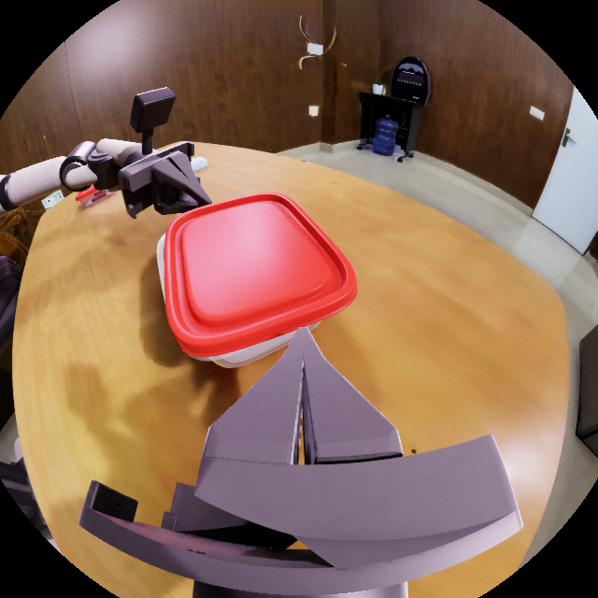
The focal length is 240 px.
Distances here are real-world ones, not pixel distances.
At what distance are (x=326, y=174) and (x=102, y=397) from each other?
45.7 cm

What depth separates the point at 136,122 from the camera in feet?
0.50

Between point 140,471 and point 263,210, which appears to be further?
point 263,210

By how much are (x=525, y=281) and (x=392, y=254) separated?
213mm

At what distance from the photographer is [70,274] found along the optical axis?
23.5cm

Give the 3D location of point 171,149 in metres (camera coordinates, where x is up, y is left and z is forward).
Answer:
(0.176, 0.150, 0.216)

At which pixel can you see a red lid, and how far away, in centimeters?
(238, 248), 16.2 centimeters

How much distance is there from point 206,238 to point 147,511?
0.664 ft

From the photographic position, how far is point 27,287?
8.71 inches

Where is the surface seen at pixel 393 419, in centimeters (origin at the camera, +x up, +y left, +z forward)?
(-8.0, -6.3, 13.8)

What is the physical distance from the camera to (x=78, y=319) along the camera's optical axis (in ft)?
0.61

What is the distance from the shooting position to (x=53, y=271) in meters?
0.24

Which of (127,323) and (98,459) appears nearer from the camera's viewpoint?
(98,459)

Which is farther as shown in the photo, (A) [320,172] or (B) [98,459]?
(A) [320,172]

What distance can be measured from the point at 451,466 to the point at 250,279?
0.13 m

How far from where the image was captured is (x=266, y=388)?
0.06 m

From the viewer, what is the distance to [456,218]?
48.28 inches

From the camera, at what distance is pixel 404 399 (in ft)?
0.48
